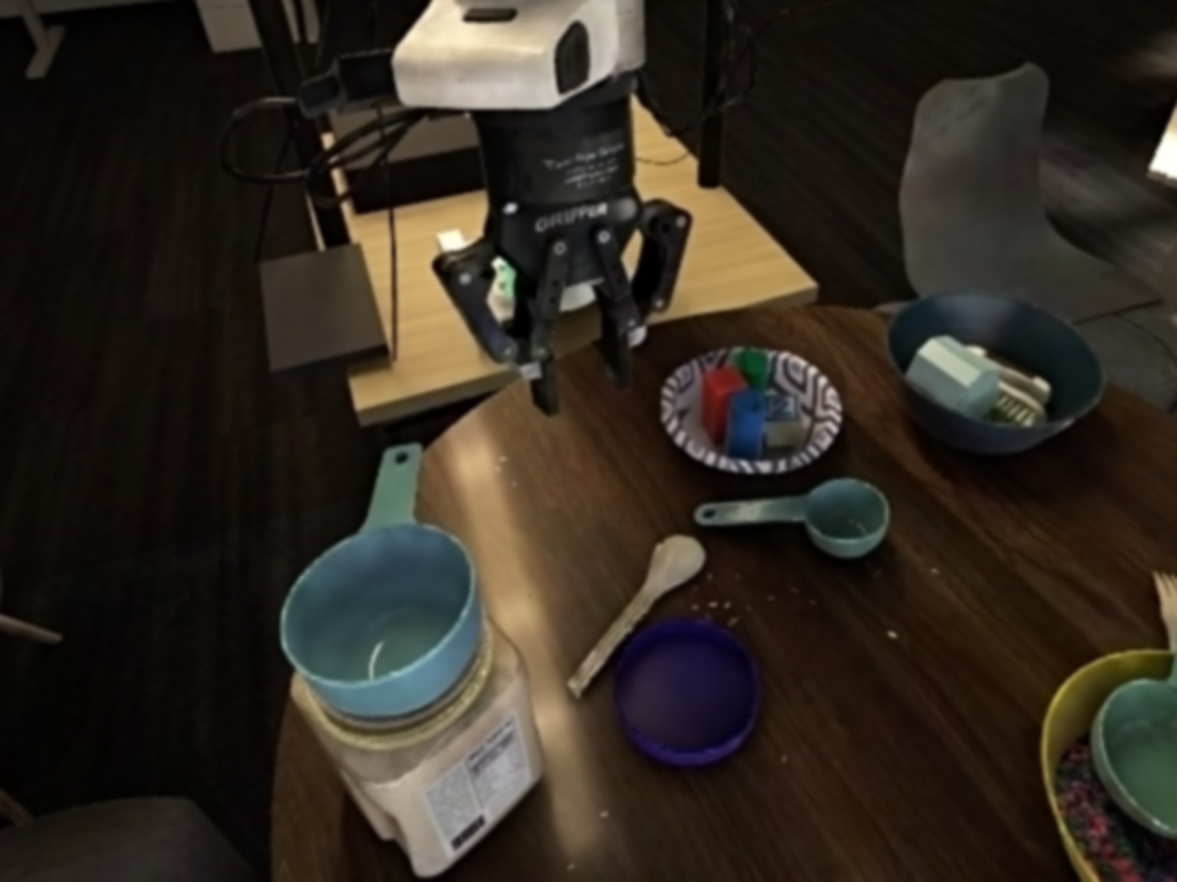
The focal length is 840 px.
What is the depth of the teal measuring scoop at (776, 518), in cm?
63.0
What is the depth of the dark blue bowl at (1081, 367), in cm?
70.1
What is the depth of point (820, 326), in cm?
83.9
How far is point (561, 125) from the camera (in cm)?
36.8
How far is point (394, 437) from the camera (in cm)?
215.3
